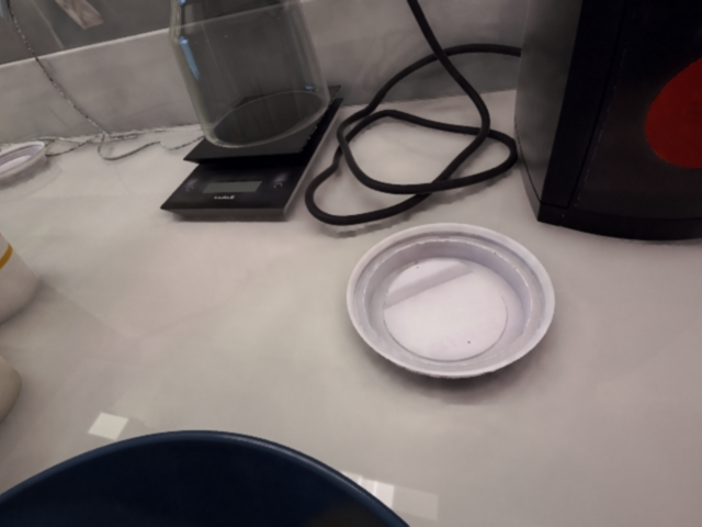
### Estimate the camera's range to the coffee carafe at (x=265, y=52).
26.6 cm

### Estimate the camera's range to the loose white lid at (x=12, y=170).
41.9 cm

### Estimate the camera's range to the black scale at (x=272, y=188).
27.8 cm

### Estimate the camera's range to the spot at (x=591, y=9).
14.9 cm

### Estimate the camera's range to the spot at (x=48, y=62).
43.2 cm

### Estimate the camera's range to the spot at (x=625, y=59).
15.2 cm

